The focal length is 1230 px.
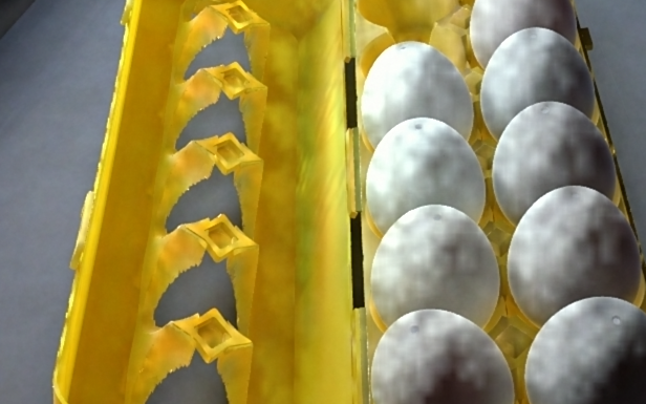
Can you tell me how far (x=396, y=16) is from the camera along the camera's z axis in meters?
0.558

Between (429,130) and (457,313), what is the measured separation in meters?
0.065

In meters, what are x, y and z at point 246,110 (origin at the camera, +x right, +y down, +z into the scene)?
(-0.030, -0.036, 0.486)

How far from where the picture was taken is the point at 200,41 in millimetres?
514

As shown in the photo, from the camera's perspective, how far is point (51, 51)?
0.593 m

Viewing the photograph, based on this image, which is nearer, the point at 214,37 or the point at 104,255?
the point at 104,255

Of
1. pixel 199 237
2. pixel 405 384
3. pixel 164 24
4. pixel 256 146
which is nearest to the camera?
pixel 405 384

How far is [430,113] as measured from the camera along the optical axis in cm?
44.6

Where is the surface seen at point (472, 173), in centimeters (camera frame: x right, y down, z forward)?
(5.1, -1.0, 42.1)

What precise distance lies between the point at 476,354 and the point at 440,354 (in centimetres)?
1.2

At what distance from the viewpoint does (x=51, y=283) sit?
1.573 ft

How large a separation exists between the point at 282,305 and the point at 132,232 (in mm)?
61

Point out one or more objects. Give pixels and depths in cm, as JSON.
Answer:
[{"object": "white egg", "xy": [586, 345], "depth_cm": 34.7}]

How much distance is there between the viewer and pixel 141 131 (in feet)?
1.583

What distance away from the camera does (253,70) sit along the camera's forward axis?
1.706ft

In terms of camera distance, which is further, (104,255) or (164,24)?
(164,24)

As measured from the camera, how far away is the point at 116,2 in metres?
0.616

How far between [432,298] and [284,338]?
0.073 m
